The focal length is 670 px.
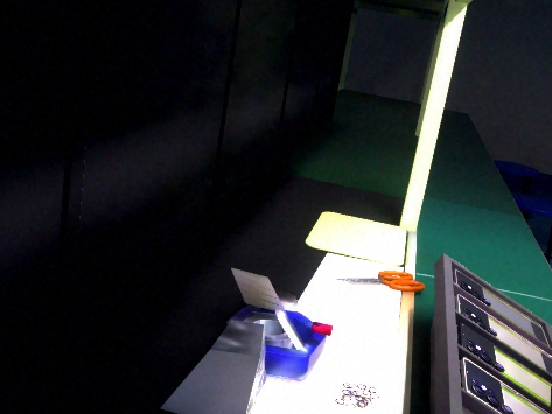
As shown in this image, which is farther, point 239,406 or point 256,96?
point 256,96

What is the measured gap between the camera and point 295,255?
1.250 m

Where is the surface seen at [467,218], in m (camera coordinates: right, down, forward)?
(0.510, 0.031, 1.749)

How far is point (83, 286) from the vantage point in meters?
0.849

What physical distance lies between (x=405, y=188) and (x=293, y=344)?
47.40 inches

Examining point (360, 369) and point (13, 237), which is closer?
point (13, 237)

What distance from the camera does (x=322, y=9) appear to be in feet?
7.117

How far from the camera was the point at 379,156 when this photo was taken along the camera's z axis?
237.5 cm

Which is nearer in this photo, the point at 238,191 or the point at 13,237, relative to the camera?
the point at 13,237

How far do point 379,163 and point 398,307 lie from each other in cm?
121.3

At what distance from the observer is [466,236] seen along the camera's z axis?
62.42 inches

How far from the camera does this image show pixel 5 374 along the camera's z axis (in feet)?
2.332

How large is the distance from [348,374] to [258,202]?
75.4 cm

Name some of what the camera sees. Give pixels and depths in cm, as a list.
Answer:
- blue tape dispenser (298,356): 80.9 cm
- grey tapered block (210,399): 70.9 cm
- light green mat (360,230): 145.7 cm

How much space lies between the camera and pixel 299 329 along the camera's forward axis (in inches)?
35.68

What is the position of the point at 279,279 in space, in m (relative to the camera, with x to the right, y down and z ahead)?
(0.006, 0.123, 1.128)

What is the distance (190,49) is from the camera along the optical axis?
104.4cm

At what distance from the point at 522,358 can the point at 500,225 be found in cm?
93.9
